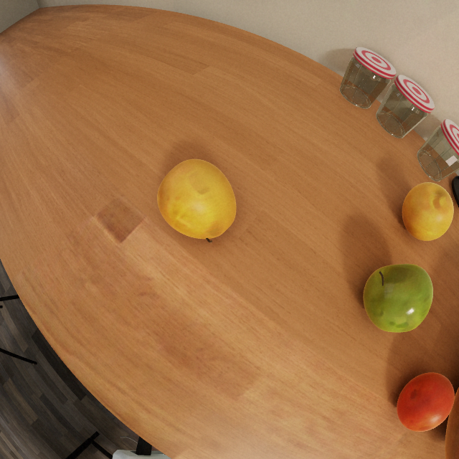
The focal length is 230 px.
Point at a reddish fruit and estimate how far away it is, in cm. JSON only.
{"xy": [429, 395], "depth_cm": 14.7}
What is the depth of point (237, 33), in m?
0.45
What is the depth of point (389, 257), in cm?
26.9
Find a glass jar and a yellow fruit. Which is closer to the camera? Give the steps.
Glass jar: at (363, 84), depth: about 32.1 cm
Yellow fruit: at (188, 202), depth: about 19.8 cm
Comparison: 19.8 < 32.1
Closer to the camera: yellow fruit
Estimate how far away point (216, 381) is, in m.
0.21
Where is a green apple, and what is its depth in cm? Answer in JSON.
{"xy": [403, 300], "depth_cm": 17.4}
